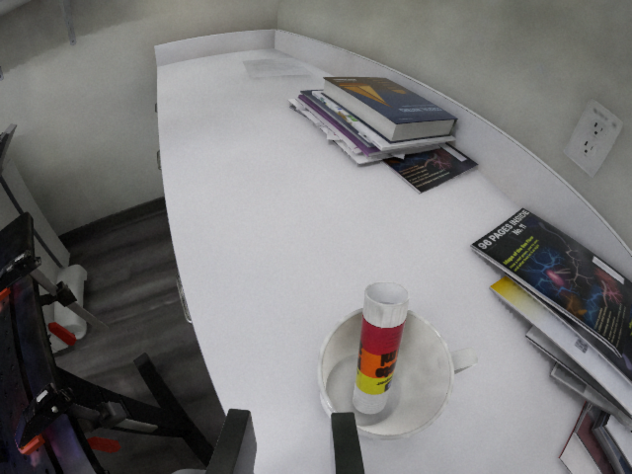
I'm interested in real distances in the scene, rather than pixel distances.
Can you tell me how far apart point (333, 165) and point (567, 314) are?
418 mm

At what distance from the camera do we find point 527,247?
0.34 metres

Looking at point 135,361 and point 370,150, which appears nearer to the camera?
point 370,150

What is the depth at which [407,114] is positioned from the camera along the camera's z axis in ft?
1.50

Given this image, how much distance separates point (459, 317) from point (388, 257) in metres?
0.12

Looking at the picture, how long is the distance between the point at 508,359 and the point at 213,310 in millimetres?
336

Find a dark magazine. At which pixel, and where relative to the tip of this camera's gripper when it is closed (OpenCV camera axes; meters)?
[573, 291], offset (0.352, 0.008, 0.178)

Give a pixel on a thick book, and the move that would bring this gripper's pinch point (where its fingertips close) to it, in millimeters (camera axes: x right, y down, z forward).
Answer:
[370, 99], offset (113, -329, 405)

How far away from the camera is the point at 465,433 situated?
0.20 metres

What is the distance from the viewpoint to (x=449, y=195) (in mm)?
439

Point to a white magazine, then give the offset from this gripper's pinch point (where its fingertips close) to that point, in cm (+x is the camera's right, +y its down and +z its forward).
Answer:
(362, 158), offset (8.9, -20.1, 38.7)

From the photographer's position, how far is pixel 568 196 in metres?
0.34

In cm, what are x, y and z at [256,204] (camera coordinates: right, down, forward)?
(-8.3, -4.5, 38.0)

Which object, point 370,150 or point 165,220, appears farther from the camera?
point 165,220

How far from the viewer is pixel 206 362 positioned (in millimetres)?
232

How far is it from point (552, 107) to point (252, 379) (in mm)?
602

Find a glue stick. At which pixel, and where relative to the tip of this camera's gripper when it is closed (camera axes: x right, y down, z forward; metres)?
(381, 298), offset (0.053, -0.023, 0.107)

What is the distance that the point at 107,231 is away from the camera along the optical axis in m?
1.38

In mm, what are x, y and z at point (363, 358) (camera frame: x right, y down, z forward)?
(33, 84, 178)

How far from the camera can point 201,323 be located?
10.17 inches

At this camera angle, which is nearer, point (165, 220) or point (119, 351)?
point (119, 351)
